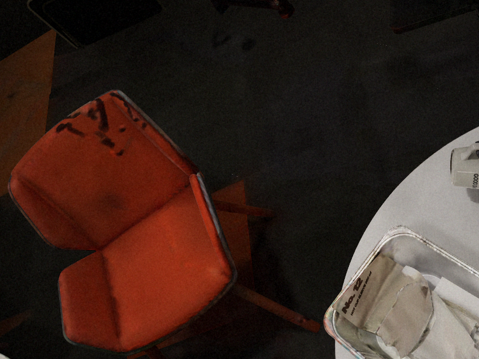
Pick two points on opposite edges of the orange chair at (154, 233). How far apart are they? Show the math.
Real span ≈ 76.0 cm
Edge pixels: (101, 94), (189, 324)
Span in pixels = √((189 − 101)² + (324 − 94)²) = 246 px
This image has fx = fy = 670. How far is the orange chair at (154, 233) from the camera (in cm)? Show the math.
Depth = focal length × real span ÷ span in pixels = 670 × 76.0 ÷ 246 = 207.0 cm
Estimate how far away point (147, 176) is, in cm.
224.4
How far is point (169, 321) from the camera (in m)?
2.030
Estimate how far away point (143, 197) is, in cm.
227.9
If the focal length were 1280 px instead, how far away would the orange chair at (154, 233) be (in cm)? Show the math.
Depth = focal length × real span ÷ span in pixels = 1280 × 76.0 ÷ 246 = 395.4 cm
